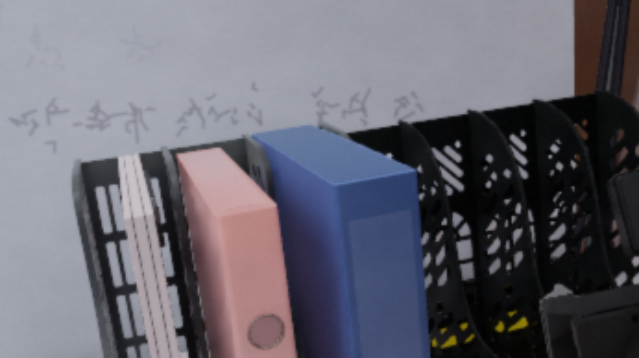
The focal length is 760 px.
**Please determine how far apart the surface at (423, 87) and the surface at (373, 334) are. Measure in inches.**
Taking depth into account, the surface at (423, 87) and the surface at (373, 334) are 23.6 in apart.

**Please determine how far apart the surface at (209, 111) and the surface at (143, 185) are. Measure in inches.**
Taking depth into account, the surface at (209, 111) and the surface at (143, 185) are 16.5 in apart.

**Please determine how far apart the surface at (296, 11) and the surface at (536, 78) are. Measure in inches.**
Taking depth into account, the surface at (296, 11) and the surface at (536, 78) are 14.5 in apart.

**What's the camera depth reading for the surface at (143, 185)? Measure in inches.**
In camera coordinates, the surface at (143, 185) has a depth of 22.0 in.

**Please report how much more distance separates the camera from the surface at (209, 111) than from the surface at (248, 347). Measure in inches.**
The surface at (209, 111) is farther from the camera than the surface at (248, 347) by 18.6 in.

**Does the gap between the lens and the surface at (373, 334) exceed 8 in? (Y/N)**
Y.

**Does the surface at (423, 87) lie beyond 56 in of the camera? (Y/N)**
N.

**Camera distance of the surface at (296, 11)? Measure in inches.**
Along the camera's viewing axis, the surface at (296, 11) is 38.5 in out.

